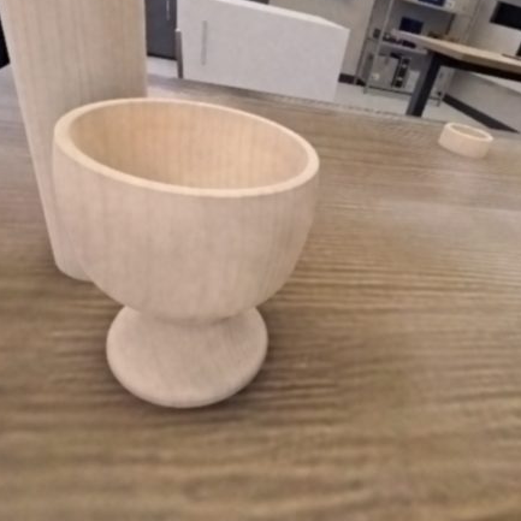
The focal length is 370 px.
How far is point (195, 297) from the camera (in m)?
0.06
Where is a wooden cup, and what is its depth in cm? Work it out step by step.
Pixel: (154, 176)
Edge pixels: (185, 99), (185, 407)
Size in pixels = 407 - 99 = 308 px
Actual size: about 7.0 cm
Distance = focal length * actual size / size in pixels = 370 * 7.0 / 308 = 8.4 cm
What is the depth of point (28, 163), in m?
0.16
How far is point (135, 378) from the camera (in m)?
0.08
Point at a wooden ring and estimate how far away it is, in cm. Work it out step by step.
Pixel: (459, 142)
Edge pixels: (441, 133), (488, 148)
Size in pixels = sqrt((488 - 441)^2 + (148 - 133)^2) = 49 px
Actual size: about 4.0 cm
Distance = focal length * actual size / size in pixels = 370 * 4.0 / 49 = 30.2 cm
